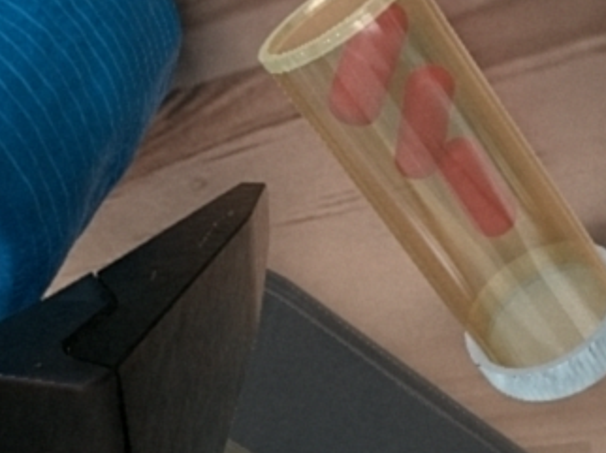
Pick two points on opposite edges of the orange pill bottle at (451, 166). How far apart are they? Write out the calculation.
Actual size ≈ 2.2 cm
Endpoints: (381, 219), (513, 120)
Size in pixels = √((513 - 381)² + (219 - 120)²) = 165 px
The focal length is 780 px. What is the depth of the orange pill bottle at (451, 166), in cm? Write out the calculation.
Distance = focal length · actual size / size in pixels = 780 · 2.2 / 165 = 10.4 cm
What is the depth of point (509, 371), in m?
0.112
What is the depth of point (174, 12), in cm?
11.1
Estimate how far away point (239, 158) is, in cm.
13.0
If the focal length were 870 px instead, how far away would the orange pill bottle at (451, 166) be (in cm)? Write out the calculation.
Distance = focal length · actual size / size in pixels = 870 · 2.2 / 165 = 11.6 cm
